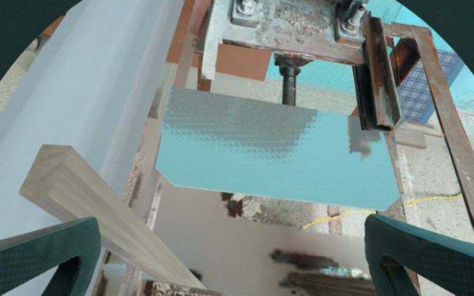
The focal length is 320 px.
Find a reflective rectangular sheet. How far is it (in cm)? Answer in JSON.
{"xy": [253, 153], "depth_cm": 47.6}
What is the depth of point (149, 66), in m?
0.48
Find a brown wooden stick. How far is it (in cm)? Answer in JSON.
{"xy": [84, 197], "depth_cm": 21.0}
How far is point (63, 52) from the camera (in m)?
0.34
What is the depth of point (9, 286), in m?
0.07
